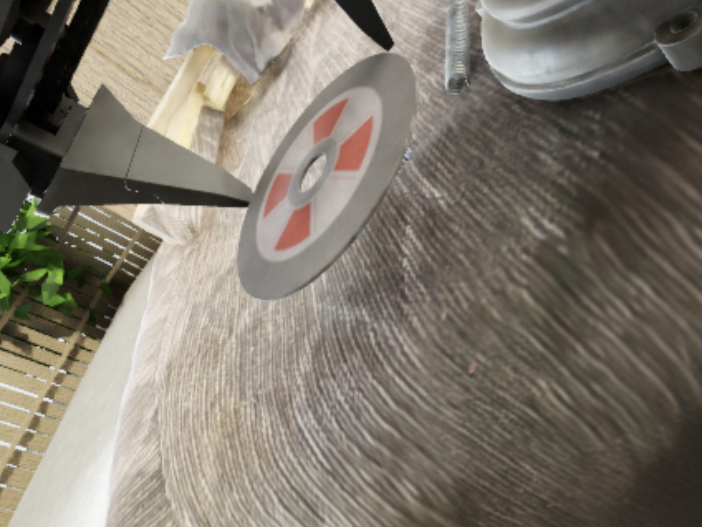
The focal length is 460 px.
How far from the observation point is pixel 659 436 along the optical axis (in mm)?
170

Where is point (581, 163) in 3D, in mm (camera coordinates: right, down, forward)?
(76, -33, 150)

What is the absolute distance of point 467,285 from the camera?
168 millimetres

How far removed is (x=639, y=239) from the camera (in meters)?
0.145

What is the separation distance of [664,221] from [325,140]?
11.5 centimetres

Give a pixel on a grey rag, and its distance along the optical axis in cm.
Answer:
(244,9), 55.0 cm

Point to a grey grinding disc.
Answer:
(315, 237)

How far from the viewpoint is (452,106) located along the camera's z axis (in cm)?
23.0

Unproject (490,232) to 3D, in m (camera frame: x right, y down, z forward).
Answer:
(0.052, -0.011, 0.168)

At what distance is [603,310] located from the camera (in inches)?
6.09

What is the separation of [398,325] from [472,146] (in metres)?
0.080

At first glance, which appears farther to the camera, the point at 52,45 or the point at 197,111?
the point at 197,111

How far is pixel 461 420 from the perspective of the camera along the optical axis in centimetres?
17.7

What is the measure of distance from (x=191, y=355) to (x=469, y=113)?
8.53 inches

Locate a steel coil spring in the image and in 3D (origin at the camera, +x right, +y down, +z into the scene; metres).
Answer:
(459,35), at (0.056, -0.118, 0.240)

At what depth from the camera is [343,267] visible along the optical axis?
23.1 centimetres

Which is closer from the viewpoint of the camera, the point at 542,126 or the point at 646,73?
the point at 646,73

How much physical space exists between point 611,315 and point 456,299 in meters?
0.052

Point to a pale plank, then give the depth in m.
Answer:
[219,85], 0.612 m

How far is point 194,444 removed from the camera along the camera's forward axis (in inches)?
9.47
